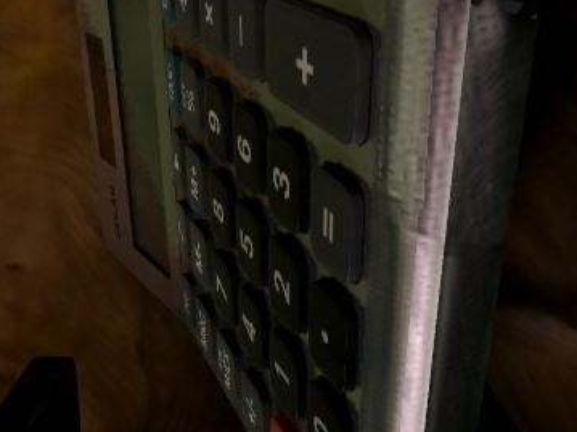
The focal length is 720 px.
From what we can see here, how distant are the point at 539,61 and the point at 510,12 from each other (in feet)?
0.060

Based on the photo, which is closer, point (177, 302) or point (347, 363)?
point (347, 363)

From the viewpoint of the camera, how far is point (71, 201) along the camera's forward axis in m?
0.231

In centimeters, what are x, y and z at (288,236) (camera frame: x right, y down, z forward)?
(0.0, 0.3, 10.9)

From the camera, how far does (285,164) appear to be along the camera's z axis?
100mm

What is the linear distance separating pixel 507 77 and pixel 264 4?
0.133 feet

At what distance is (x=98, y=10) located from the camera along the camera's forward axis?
174 mm

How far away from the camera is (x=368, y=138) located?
82 millimetres

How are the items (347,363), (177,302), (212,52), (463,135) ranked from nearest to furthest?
(463,135) → (347,363) → (212,52) → (177,302)

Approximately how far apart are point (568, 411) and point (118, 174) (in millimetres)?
127

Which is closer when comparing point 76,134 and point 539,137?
point 539,137

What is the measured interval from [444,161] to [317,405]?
4.8cm

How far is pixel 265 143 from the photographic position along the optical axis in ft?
0.358

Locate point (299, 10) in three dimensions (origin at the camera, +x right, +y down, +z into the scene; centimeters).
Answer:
(0.1, -2.5, 8.7)

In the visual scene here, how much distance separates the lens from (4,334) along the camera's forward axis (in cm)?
23.7

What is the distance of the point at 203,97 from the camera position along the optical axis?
0.132 m

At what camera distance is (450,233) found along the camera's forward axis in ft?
0.260
